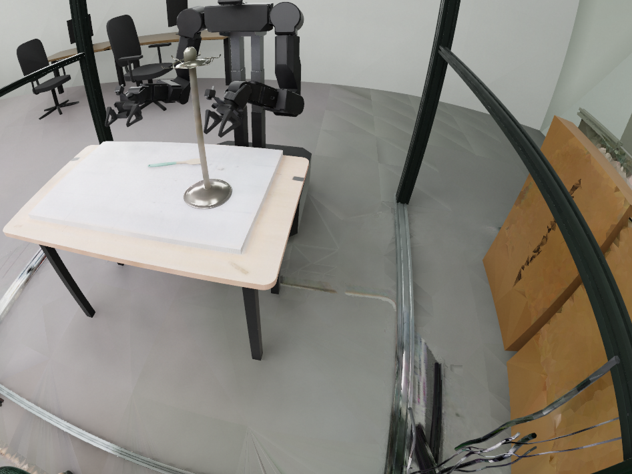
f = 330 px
**What's the camera's distance to the spot at pixel (141, 407)?**
98.3 centimeters

**At what distance from the camera does the steel utensil stand at (207, 195) appear?**
89.9 centimeters

**In this picture, how far from the camera is the spot at pixel (28, 221)?**
80.1 centimeters

**From the camera, how far is the spot at pixel (478, 221)?**
193.8 centimeters

